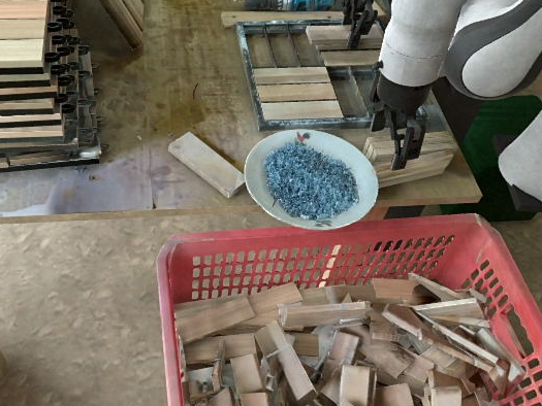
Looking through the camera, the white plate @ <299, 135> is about 38.0 inches away.
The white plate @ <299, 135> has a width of 8.5 inches.
